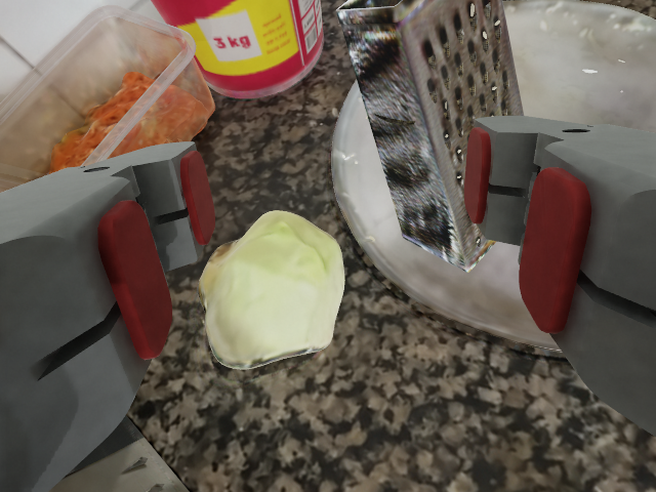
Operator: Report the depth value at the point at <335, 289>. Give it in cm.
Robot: 24.4 centimetres
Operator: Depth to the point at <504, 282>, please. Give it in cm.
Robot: 28.0 centimetres
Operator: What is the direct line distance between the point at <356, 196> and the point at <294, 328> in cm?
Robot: 14.5 centimetres
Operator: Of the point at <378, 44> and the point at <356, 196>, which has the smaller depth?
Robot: the point at <378, 44>
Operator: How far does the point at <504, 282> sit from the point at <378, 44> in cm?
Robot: 20.2 centimetres
